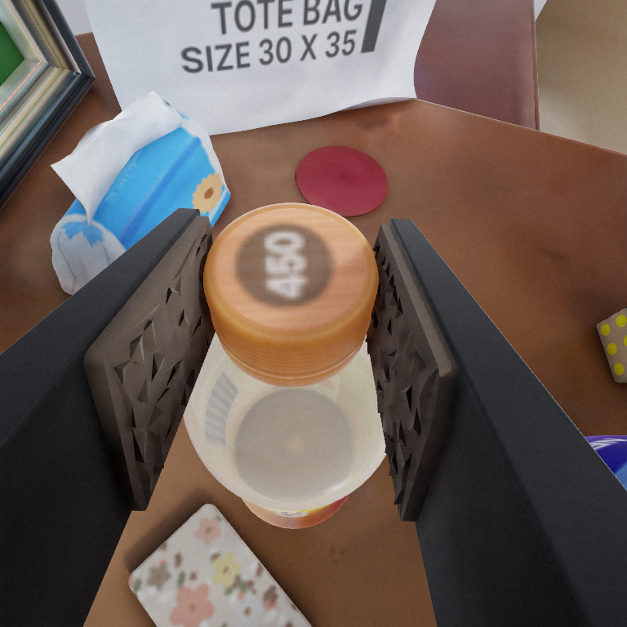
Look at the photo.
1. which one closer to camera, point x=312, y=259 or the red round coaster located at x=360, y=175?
point x=312, y=259
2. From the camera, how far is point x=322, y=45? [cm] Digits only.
38.4
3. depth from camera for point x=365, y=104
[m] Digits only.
0.463
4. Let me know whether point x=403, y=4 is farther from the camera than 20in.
no
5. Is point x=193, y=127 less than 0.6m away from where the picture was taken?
yes
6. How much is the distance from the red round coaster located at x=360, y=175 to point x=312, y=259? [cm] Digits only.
37.4
